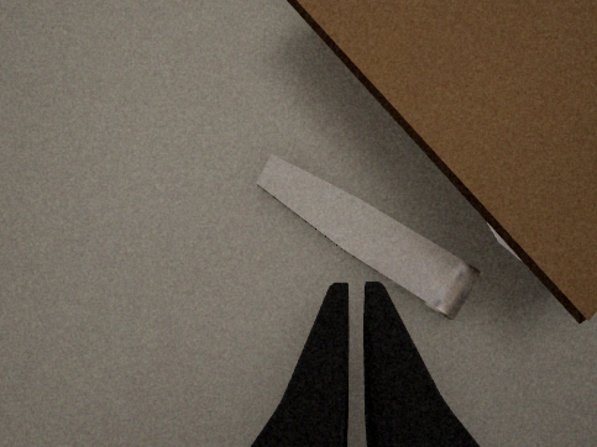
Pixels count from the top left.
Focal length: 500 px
1. Distance of the small white strip at (351,231) from the gripper fingertips (m)?
0.044 m
2. Are the gripper and pixel (407,37) aligned to within 0.02 m? True or false?
false
3. Is pixel (302,185) within a radius of 0.1 m around the gripper fingertips? True or false?
true
